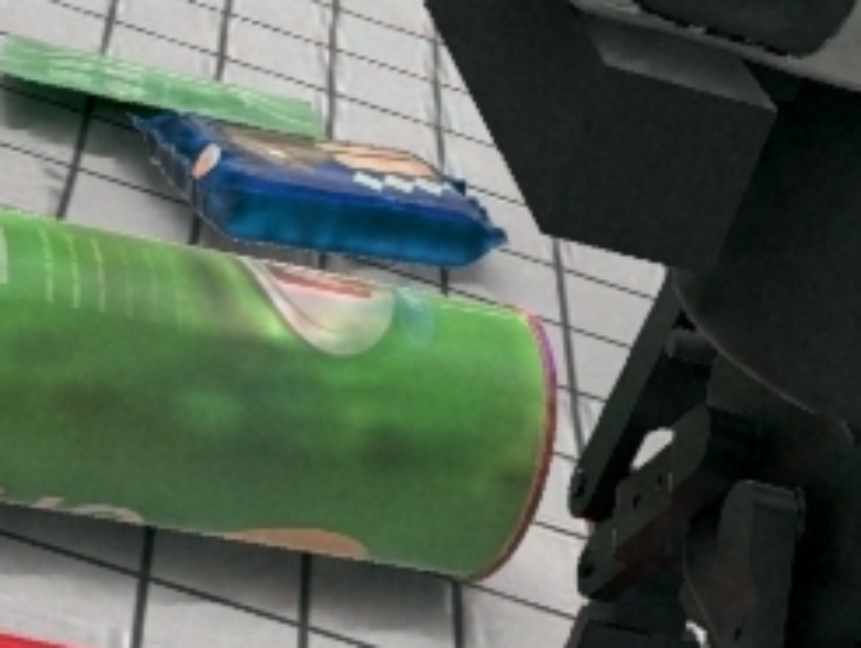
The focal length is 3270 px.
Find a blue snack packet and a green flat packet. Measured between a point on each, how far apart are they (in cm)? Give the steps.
Blue snack packet: pixel (253, 180), depth ≈ 91.3 cm
Green flat packet: pixel (75, 75), depth ≈ 95.5 cm
Gap in the image plane ≈ 6.3 cm
Depth gap = 95.5 − 91.3 = 4.2 cm
Straight-line distance = √(gap in the image plane² + depth gap²) = √(6.3² + 4.2²) = 7.6 cm
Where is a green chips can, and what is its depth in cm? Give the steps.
Pixel: (78, 411)
Opposite edges: (60, 510), (117, 231)
Span in the image = √((117 − 60)² + (510 − 231)²) = 285 px
Real span ≈ 6.2 cm
Distance from the camera = focal length × real span / span in the image = 3270 × 6.2 / 285 = 71.1 cm
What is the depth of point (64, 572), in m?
0.72
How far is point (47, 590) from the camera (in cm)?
70.8
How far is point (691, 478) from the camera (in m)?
0.53
